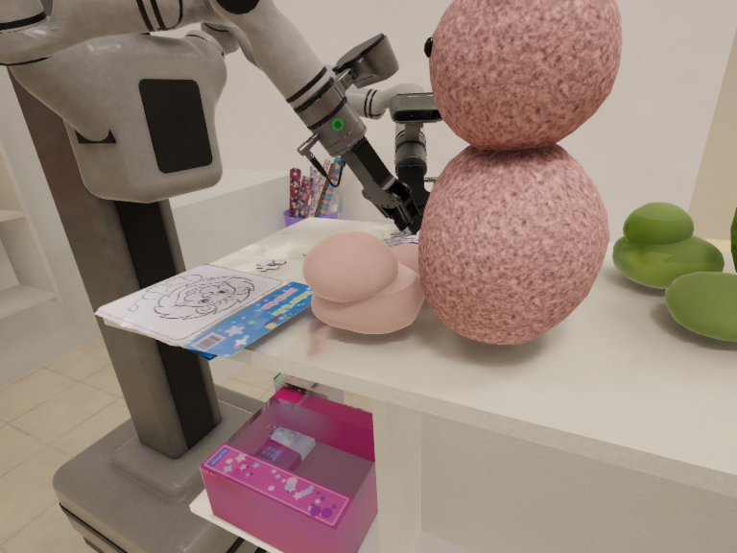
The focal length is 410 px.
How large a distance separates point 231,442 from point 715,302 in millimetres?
692

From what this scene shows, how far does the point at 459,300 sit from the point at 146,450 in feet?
3.742

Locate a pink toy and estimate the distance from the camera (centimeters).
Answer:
(528, 253), 25.5 centimeters

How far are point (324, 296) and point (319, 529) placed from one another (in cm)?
39.9

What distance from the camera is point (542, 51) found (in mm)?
221

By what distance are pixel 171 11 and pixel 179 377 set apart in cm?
86.3

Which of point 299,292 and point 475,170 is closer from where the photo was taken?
point 475,170

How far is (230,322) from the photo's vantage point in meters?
0.381

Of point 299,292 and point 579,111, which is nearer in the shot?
point 579,111

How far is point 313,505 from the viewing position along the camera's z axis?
1.886ft

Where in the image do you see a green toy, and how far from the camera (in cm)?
(653, 261), 39.9 cm

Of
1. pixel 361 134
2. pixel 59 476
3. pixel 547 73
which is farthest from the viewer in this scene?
pixel 59 476

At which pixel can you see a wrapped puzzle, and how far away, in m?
(229,302), 0.417 m

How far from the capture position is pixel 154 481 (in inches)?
40.02

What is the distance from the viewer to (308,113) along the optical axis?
45.5 cm

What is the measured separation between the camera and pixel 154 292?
45.0 centimetres

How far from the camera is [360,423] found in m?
0.717

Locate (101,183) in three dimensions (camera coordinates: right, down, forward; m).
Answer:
(-0.471, -0.163, 0.719)

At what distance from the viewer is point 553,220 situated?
254 millimetres

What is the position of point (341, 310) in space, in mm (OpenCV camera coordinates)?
(-23, 28, 341)
